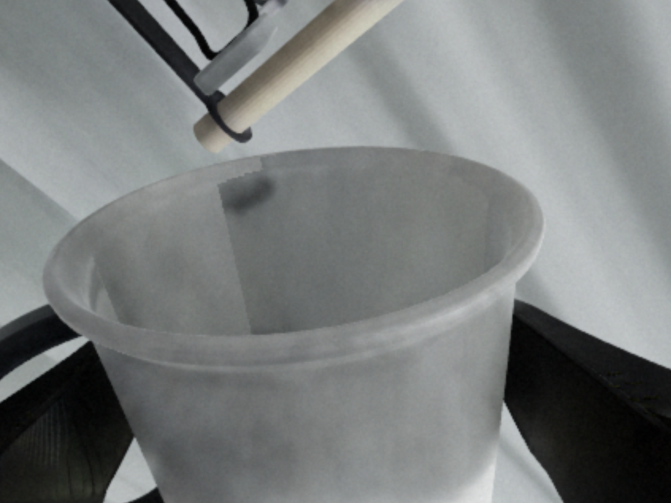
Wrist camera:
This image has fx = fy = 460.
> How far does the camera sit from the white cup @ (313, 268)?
15.1 cm.
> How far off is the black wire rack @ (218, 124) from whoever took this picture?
15.9 cm.
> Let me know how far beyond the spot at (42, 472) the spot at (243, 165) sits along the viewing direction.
5.8 cm.
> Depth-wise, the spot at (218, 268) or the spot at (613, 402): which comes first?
The spot at (613, 402).
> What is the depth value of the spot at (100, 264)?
9.8 cm.
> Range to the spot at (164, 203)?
12.0 cm.
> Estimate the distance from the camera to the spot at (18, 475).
7.1 cm.
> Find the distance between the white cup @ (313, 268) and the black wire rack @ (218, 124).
6.1 cm.
